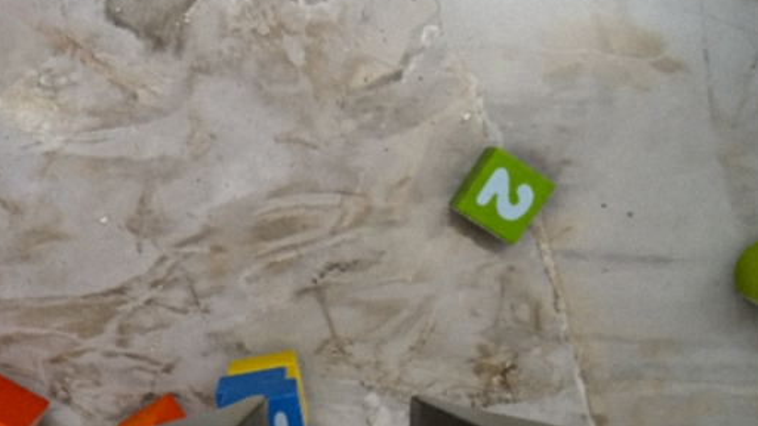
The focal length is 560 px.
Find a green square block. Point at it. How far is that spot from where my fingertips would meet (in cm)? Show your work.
Where the fingertips would meet: at (335, 414), depth ~ 17.6 cm
Green square block: at (493, 203), depth ~ 22.1 cm
Ahead = object depth - fingertip depth = 22.1 - 17.6 = 4.5 cm
Right of the fingertips ~ 6.4 cm
Down from the fingertips ~ -6.8 cm
Total distance = sqrt(ahead**2 + right**2 + down**2) = sqrt(4.5**2 + 6.4**2 + (-6.8)**2) = 10.4 cm
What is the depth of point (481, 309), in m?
0.243
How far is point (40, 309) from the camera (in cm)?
23.9
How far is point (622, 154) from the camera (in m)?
0.233
